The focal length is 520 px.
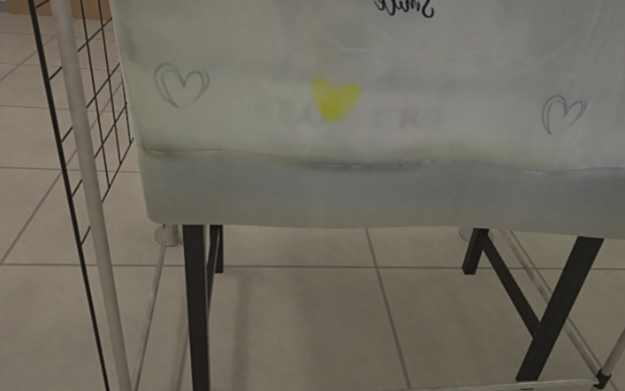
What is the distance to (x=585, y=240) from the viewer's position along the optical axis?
1.121m

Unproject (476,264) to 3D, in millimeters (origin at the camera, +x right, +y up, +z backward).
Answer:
(569, -238, -1764)

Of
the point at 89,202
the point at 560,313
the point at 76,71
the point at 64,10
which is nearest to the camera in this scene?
the point at 64,10

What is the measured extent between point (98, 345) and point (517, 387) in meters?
0.948

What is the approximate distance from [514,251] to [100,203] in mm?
1334

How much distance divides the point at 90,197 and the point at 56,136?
10.4 cm

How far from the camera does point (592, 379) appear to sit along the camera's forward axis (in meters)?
1.248

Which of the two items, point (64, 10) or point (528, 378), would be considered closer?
point (64, 10)

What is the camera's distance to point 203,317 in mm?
1143

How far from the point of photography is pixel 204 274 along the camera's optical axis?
108.2cm

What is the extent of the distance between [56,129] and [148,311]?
26.25 inches

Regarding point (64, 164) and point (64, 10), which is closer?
point (64, 10)

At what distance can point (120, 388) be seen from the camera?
1053 millimetres

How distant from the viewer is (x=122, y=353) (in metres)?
1.002

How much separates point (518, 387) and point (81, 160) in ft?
3.527

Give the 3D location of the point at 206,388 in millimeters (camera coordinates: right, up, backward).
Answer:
(-257, -470, -1270)

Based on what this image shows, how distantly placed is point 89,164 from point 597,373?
124.6 centimetres

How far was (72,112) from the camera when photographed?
74.0 cm

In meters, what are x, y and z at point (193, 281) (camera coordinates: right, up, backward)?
(-0.246, -0.179, -1.087)

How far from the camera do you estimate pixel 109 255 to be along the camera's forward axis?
884 millimetres

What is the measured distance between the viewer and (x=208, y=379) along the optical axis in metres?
1.255

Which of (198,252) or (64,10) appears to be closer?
(64,10)

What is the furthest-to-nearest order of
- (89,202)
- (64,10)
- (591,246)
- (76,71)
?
(591,246) > (89,202) > (76,71) > (64,10)
